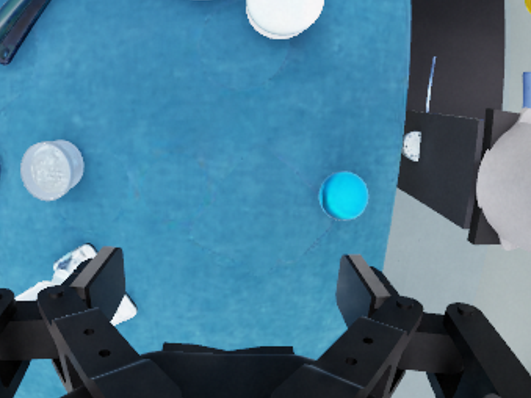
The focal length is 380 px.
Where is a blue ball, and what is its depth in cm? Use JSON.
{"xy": [339, 191], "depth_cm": 36.8}
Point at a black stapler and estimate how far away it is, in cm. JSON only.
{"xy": [28, 2], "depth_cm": 32.8}
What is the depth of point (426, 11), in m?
0.913
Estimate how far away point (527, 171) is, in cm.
33.2
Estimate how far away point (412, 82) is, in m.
0.968
